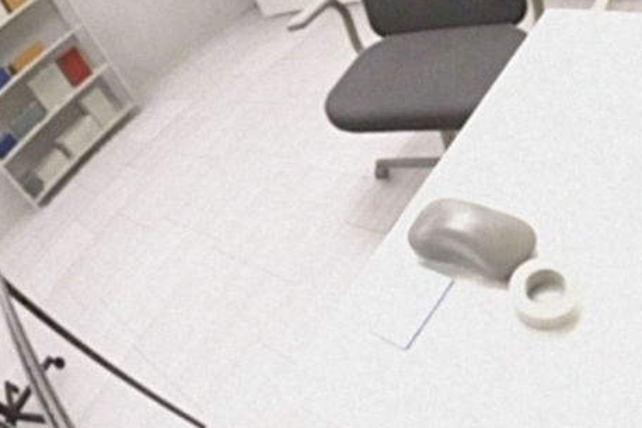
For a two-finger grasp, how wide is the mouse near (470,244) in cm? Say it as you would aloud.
Six centimetres
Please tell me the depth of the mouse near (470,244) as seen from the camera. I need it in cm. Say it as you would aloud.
Thirty-three centimetres
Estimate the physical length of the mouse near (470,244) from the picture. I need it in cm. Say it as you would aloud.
Ten centimetres
